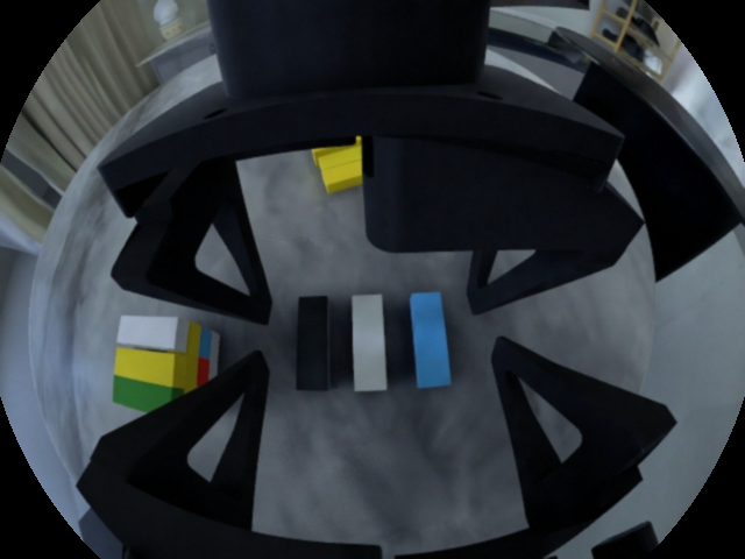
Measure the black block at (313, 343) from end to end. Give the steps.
True span ≈ 5.1 cm
Endpoints: (313, 295), (313, 391)
Span in pixels = 391 − 295 = 96 px
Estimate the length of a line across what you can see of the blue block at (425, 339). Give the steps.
True span ≈ 1.7 cm
Endpoints: (413, 341), (445, 338)
Span in pixels = √((445 − 413)² + (341 − 338)²) = 32 px
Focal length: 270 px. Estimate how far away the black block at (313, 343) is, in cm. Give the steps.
Distance = focal length × true span / span in pixels = 270 × 5.1 / 96 = 14.3 cm
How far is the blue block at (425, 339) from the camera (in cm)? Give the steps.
Distance = focal length × true span / span in pixels = 270 × 1.7 / 32 = 14.3 cm
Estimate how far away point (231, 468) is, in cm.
7.4
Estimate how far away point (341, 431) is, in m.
0.126
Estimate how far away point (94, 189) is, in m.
0.221
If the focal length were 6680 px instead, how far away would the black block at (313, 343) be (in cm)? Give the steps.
Distance = focal length × true span / span in pixels = 6680 × 5.1 / 96 = 354.9 cm
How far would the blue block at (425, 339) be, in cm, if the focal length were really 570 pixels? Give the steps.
Distance = focal length × true span / span in pixels = 570 × 1.7 / 32 = 30.3 cm
